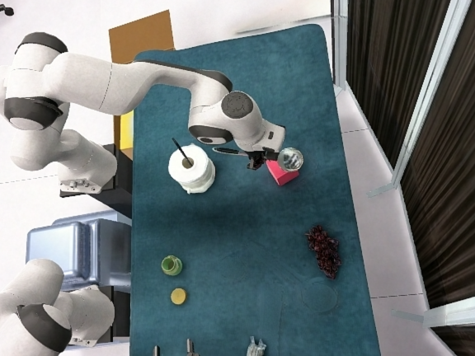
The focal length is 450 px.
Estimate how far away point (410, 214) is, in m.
1.870
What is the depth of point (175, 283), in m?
1.399
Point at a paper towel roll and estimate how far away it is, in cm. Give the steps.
Location: (183, 171)
Endpoints: (175, 151), (210, 186)
Span in pixels = √((210 − 175)² + (186 − 151)²) = 49 px
Actual span ≈ 15.9 cm
Distance from the camera = focal length × actual span ÷ span in pixels = 450 × 15.9 ÷ 49 = 146.0 cm
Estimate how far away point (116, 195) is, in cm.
166.1
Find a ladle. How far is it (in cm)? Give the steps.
Location: (286, 160)
Endpoints: (289, 147), (289, 172)
Span in pixels = 172 − 147 = 25 px
Actual span ≈ 7.1 cm
Distance from the camera = focal length × actual span ÷ span in pixels = 450 × 7.1 ÷ 25 = 127.8 cm
